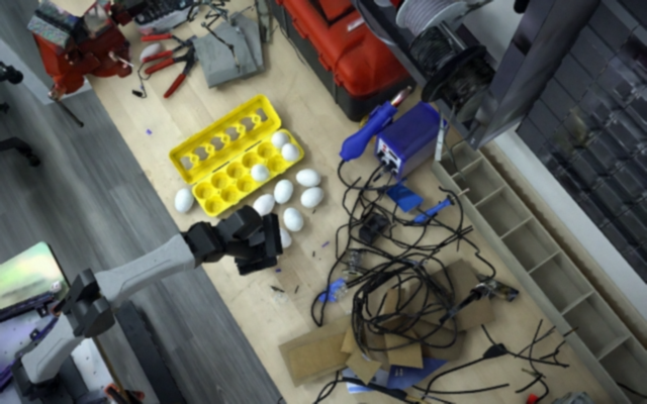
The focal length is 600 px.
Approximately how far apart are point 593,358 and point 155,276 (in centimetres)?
96.0

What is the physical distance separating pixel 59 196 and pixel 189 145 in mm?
1277

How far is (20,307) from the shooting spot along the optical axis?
4.804 feet

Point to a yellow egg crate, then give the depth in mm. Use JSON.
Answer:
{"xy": [237, 185], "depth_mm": 1529}

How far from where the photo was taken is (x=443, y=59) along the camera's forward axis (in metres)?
1.128

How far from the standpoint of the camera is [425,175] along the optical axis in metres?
1.558

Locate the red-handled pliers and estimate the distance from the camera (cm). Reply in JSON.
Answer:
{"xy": [189, 64], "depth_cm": 166.9}

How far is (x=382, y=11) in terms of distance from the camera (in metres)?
1.383

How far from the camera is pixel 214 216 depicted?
1.533 meters

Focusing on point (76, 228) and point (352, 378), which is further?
point (76, 228)

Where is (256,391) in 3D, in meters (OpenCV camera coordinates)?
(-0.255, 0.718, 2.284)

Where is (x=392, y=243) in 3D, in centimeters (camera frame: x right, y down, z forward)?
(17.2, 10.4, 150.0)

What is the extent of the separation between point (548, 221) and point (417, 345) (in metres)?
0.451

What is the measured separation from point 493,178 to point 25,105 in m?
2.162

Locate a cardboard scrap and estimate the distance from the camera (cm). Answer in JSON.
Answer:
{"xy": [360, 370], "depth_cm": 134.5}

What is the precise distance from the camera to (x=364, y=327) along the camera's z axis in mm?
1404

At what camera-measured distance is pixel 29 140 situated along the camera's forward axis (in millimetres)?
2647

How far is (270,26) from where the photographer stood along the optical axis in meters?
1.715

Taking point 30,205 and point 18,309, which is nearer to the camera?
point 18,309

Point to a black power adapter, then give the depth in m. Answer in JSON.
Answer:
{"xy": [380, 226], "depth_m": 1.469}

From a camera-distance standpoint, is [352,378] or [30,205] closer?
[352,378]
